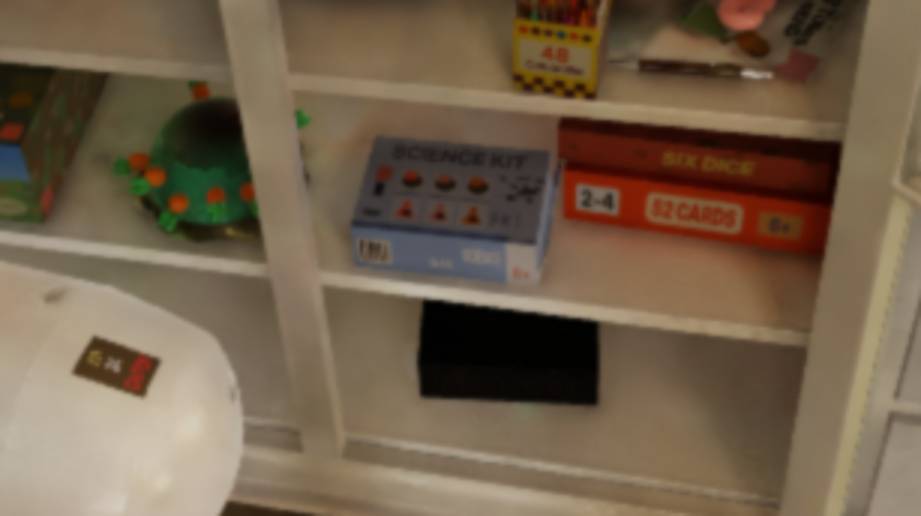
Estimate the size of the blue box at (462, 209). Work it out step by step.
True span ≈ 20.4 cm
Edges: (357, 198), (551, 220)
Apparent span = √((551 − 357)² + (220 − 198)²) = 195 px
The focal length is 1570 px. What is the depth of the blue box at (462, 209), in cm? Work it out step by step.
Depth = focal length × true span / apparent span = 1570 × 20.4 / 195 = 164.2 cm
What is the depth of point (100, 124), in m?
1.855
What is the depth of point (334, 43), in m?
1.480
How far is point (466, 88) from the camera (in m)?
1.414
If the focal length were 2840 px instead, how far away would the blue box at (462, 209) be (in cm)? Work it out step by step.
Depth = focal length × true span / apparent span = 2840 × 20.4 / 195 = 297.1 cm
